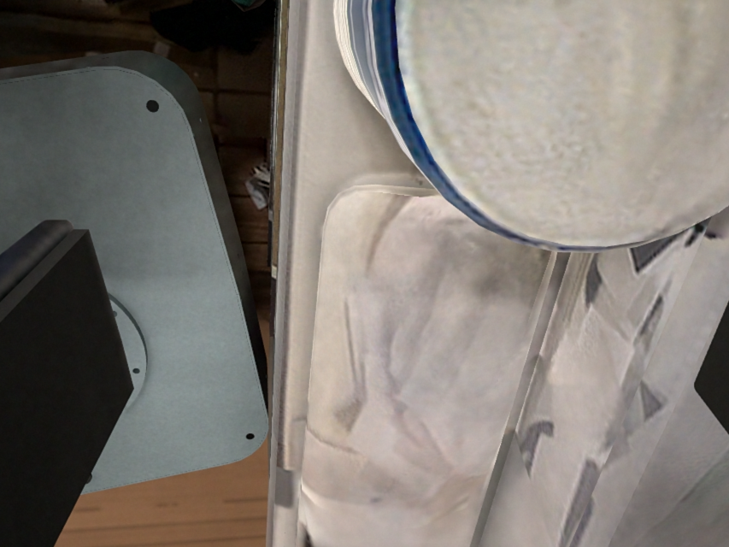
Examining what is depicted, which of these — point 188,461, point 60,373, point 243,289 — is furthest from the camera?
point 188,461

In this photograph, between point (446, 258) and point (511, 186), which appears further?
point (446, 258)

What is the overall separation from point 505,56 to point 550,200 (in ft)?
0.094

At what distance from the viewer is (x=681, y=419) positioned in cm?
17.4

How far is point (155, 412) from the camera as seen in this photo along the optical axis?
73.5cm

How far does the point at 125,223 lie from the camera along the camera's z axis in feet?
1.993

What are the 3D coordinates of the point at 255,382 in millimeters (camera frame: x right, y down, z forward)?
(-148, 148, 740)

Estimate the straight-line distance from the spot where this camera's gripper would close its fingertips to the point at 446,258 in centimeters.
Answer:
13.5

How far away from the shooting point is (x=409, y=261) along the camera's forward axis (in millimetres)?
209

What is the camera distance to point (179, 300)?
2.176 feet

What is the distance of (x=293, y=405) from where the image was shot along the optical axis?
0.884 ft

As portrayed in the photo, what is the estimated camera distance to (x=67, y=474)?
66 millimetres

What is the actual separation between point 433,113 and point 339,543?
0.847 feet

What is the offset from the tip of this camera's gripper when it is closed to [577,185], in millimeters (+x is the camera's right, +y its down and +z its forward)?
(32, -23, 24)

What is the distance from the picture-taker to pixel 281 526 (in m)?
0.310

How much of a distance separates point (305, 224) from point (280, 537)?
0.641ft

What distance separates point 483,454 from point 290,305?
0.118 metres

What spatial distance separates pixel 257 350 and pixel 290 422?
1.699 feet

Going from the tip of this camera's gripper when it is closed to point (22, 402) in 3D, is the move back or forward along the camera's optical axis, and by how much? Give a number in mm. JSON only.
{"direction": "back", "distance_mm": 22}

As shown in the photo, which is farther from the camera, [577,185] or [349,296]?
[349,296]

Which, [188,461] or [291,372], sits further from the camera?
[188,461]

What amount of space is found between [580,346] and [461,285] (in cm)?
6.8

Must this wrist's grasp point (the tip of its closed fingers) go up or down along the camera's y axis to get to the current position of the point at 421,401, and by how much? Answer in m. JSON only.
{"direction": "down", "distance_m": 0.048}

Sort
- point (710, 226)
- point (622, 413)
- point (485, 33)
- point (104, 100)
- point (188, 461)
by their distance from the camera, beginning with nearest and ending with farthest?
point (485, 33)
point (710, 226)
point (622, 413)
point (104, 100)
point (188, 461)

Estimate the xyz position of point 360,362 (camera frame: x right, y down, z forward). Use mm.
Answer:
(-2, 38, 230)

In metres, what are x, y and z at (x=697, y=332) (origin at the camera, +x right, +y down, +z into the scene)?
(0.099, 0.017, 0.163)

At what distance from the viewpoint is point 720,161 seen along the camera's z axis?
107 millimetres
